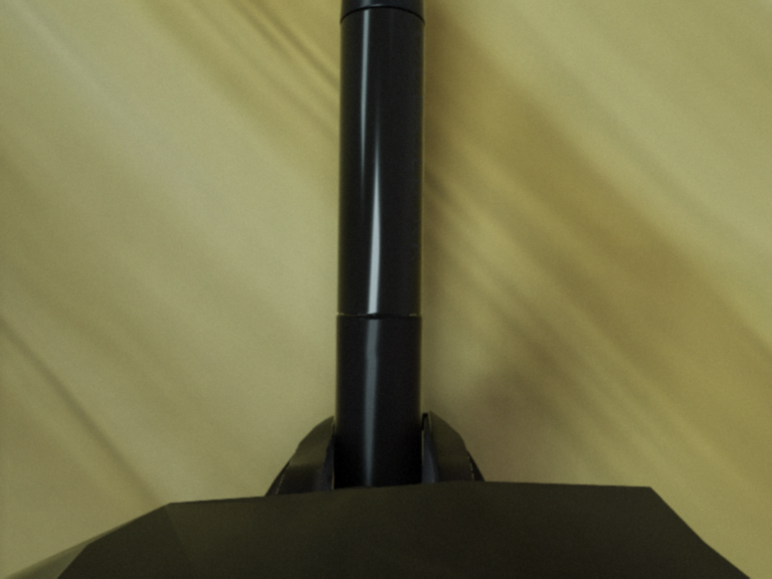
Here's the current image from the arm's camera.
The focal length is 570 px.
<question>Find the true width of the black marker pen at pixel (380, 80). In cm, please.</question>
<answer>1.7 cm</answer>
<question>What is the longest dimension of the black marker pen at pixel (380, 80)? In cm, please.</question>
<answer>6.0 cm</answer>
